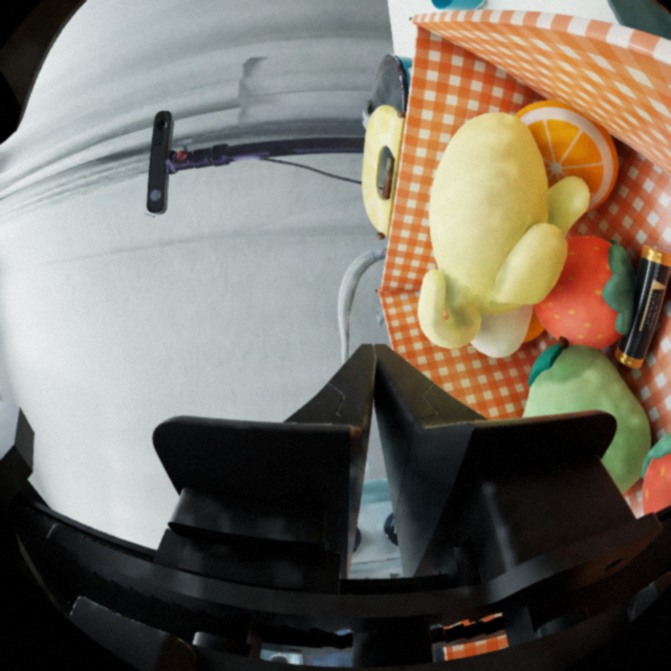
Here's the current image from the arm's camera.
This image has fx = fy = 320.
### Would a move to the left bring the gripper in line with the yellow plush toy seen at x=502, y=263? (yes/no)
no

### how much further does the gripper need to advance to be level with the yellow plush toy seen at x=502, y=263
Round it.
About 2 centimetres, forward only.

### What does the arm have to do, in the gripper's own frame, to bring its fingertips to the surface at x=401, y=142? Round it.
Move 2 centimetres to the right, 8 centimetres up and 8 centimetres forward.

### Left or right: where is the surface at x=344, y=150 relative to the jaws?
Left, as far as I can tell.

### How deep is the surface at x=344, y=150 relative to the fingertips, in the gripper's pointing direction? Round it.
Looks like 42 centimetres.

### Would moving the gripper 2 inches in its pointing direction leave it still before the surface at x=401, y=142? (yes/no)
yes

